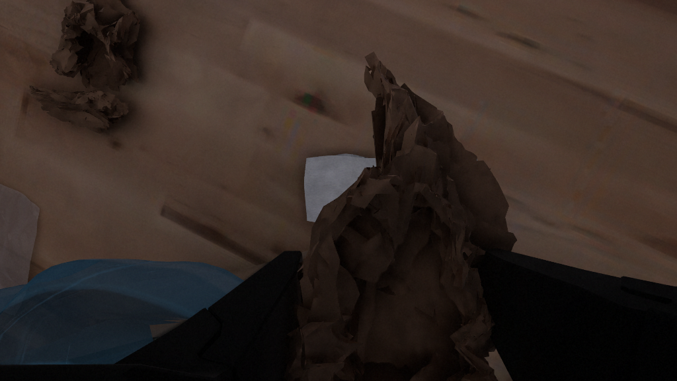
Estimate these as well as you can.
Question: i need the depth for the brown paper scrap near (354, 233)
Answer: 81 mm

Question: The surface at (488, 291) or the brown crumpled paper ball near (94, 32): which one is nearer the camera?
Answer: the surface at (488, 291)

Question: Which is closer to the camera if you compare the flat brown crumpled paper near (78, 110) and the surface at (326, 366)?
Answer: the surface at (326, 366)

Question: Measure the straight-line distance from the brown crumpled paper ball near (94, 32) to the brown paper scrap near (354, 233).
Answer: 358 mm

Question: Need to know if the surface at (587, 57) is further from the camera than the surface at (166, 237).
Answer: no

